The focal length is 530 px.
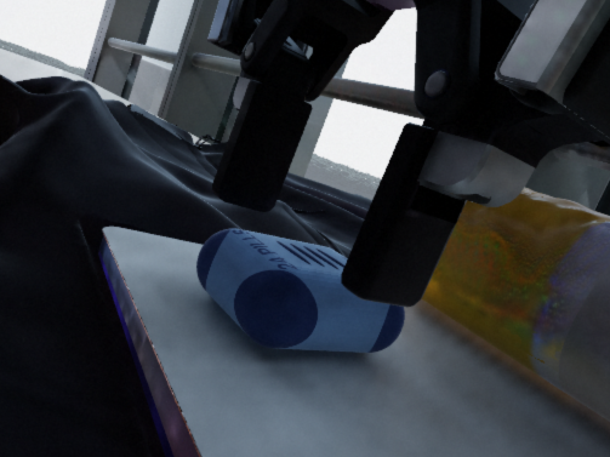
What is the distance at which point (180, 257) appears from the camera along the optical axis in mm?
169

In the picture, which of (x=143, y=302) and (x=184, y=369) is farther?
(x=143, y=302)

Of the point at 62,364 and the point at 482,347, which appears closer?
the point at 62,364

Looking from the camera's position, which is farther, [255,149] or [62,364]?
[255,149]

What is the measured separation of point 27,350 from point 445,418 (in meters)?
0.096

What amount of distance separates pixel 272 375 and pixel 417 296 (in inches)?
1.45

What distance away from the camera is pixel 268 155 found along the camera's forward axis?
166mm

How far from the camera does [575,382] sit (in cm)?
16.6

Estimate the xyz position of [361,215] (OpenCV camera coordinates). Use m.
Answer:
(0.049, -0.012, 0.465)

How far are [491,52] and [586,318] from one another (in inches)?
3.42

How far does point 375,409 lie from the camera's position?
121 mm

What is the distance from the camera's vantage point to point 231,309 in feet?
0.419

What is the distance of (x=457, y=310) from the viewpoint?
0.203m

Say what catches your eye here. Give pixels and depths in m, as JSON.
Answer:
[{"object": "light blue box", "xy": [255, 281], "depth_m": 0.122}]

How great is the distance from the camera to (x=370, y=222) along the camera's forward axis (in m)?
0.111

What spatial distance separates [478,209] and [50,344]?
0.154m

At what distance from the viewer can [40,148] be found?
190 millimetres

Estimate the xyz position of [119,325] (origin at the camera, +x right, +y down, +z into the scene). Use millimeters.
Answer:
(-47, 25, 132)
